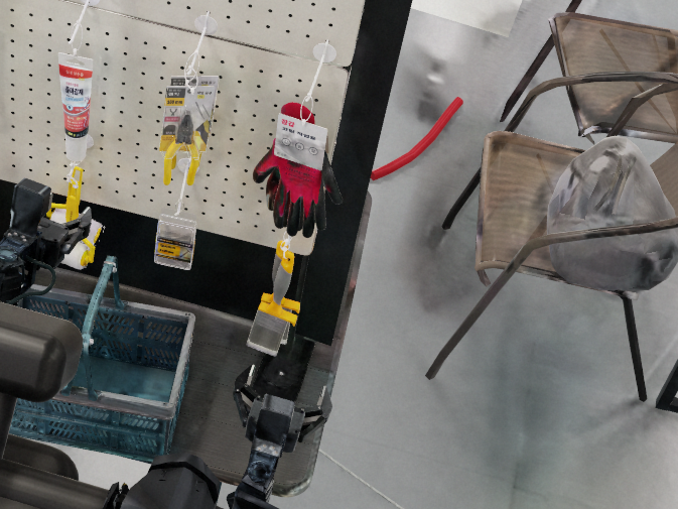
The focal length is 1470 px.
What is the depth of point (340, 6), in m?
2.029
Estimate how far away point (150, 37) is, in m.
2.136
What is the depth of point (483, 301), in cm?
329.0
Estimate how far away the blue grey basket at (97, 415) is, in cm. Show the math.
True size ≈ 30.9 cm
Edge pixels: (81, 448), (117, 262)
Size in the image = √((117 − 81)² + (448 − 262)²) = 189 px
Depth = focal length × true size / size in the image = 1470 × 30.9 / 189 = 240.3 cm
